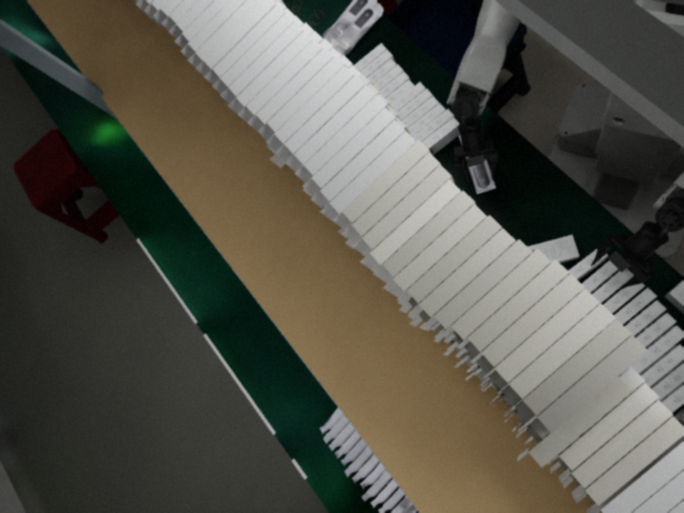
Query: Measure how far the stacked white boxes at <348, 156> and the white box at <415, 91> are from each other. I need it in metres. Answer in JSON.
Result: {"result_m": 0.79}
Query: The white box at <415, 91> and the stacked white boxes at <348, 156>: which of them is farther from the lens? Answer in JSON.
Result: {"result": "white box"}
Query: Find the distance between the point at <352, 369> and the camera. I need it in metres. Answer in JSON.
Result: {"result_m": 1.18}
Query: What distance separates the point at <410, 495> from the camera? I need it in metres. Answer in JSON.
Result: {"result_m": 1.10}
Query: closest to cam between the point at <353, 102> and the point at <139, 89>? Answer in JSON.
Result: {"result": "point at <353, 102>"}
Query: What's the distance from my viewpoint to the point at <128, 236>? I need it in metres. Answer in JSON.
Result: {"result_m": 2.92}
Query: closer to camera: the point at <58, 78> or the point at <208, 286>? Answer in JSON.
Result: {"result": "point at <58, 78>"}
